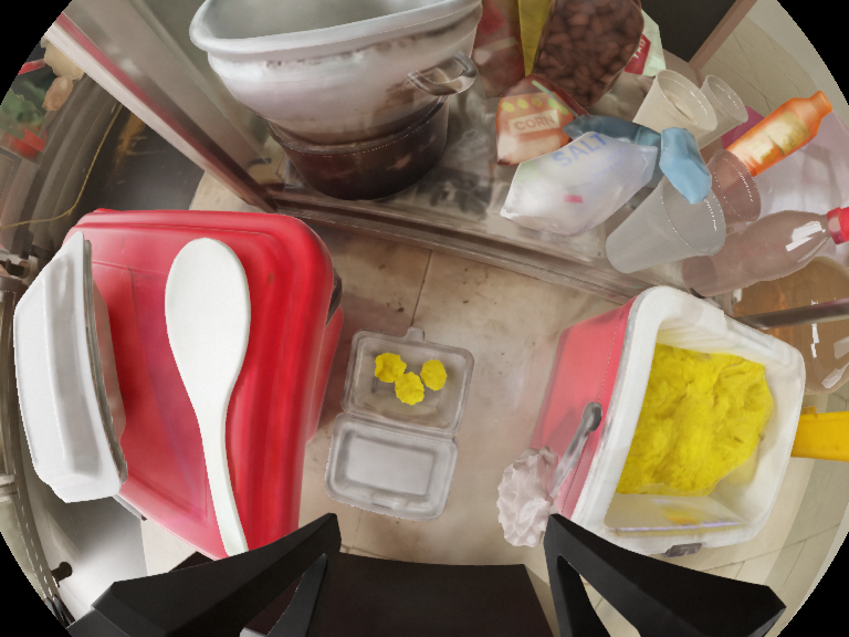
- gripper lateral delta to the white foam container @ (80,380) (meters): left by 0.21
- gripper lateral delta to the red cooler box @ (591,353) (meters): right by 0.16
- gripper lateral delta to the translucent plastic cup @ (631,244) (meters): right by 0.21
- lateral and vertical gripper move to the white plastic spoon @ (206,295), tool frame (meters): left by 0.13 and up by 0.07
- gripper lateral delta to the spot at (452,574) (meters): right by 0.02
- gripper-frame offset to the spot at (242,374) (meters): left by 0.11, up by 0.03 and forward by 0.06
